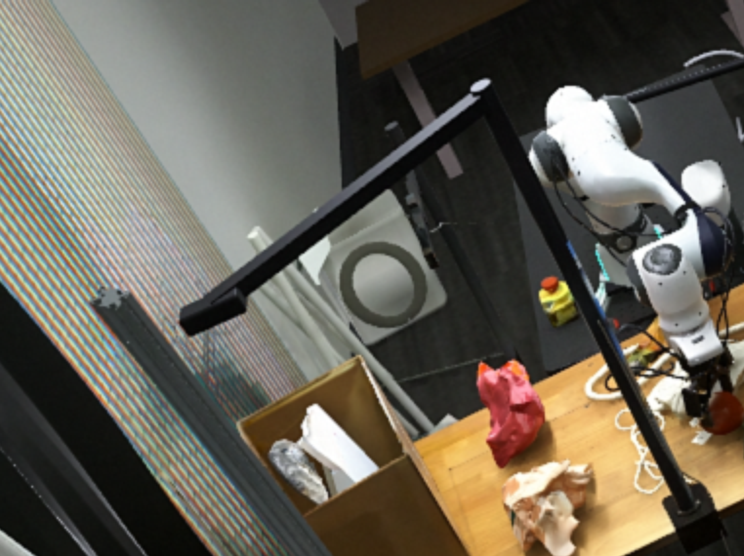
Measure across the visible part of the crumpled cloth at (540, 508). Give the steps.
True span ≈ 15.1 cm
Edges: (532, 544), (552, 462)
Apparent span = √((552 − 532)² + (544 − 462)²) = 84 px
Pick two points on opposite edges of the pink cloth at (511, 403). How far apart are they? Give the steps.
True span ≈ 17.1 cm
Edges: (505, 364), (519, 452)
Apparent span = √((519 − 505)² + (452 − 364)²) = 89 px
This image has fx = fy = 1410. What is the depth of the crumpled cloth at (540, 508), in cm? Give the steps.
Depth = focal length × true span ÷ apparent span = 1410 × 15.1 ÷ 84 = 253.5 cm
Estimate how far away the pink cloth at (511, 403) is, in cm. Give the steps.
Depth = focal length × true span ÷ apparent span = 1410 × 17.1 ÷ 89 = 270.9 cm
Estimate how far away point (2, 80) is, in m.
2.822
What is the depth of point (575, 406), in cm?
279.2
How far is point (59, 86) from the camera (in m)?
3.132
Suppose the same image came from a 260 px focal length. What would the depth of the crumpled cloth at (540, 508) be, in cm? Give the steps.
Depth = focal length × true span ÷ apparent span = 260 × 15.1 ÷ 84 = 46.7 cm
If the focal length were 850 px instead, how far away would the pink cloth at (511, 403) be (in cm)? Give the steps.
Depth = focal length × true span ÷ apparent span = 850 × 17.1 ÷ 89 = 163.3 cm
